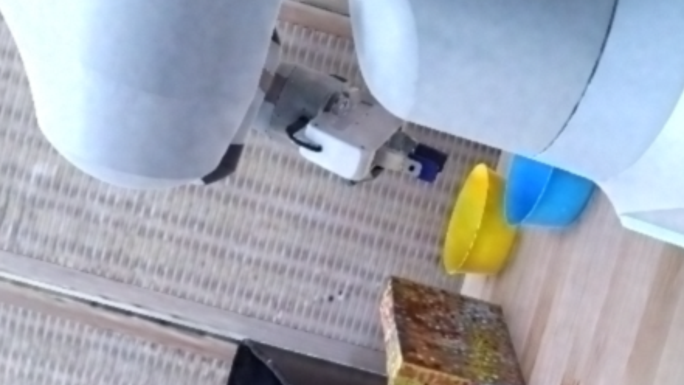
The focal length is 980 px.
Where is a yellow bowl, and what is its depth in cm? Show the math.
Pixel: (480, 249)
Edge pixels: (469, 272), (501, 175)
Size in the image = sqrt((501 - 469)^2 + (272 - 175)^2) = 102 px
Actual size ≈ 10.1 cm
Distance = focal length * actual size / size in the image = 980 * 10.1 / 102 = 97.0 cm
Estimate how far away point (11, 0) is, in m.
0.452
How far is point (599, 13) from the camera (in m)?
0.423
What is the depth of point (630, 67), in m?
0.425
